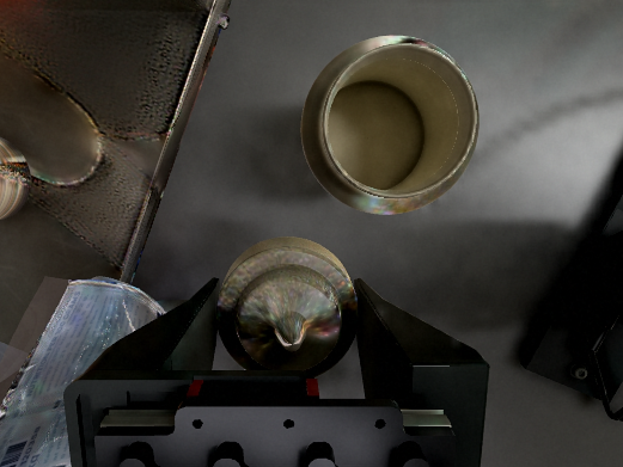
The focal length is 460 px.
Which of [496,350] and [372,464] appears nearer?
[372,464]

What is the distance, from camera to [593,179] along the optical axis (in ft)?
1.228

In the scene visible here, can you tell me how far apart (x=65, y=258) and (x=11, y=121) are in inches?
4.75

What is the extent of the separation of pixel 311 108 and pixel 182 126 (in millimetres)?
230

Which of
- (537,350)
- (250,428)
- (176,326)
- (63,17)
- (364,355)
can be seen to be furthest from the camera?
(537,350)

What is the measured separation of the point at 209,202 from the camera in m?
0.386

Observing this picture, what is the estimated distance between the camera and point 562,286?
38.8 cm

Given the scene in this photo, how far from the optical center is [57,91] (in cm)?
35.7

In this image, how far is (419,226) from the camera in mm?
384

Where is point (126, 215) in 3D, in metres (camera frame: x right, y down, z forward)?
(-0.155, -0.015, 0.372)

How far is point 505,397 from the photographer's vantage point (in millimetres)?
406

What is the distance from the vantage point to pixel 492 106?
36.7 centimetres

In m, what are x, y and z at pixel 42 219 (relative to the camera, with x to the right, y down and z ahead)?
(-0.228, -0.012, 0.375)

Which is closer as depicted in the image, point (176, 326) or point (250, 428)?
point (250, 428)

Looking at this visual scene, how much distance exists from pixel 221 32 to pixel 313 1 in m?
0.077

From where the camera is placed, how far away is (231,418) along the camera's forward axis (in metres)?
0.099

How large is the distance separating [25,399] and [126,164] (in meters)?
0.189
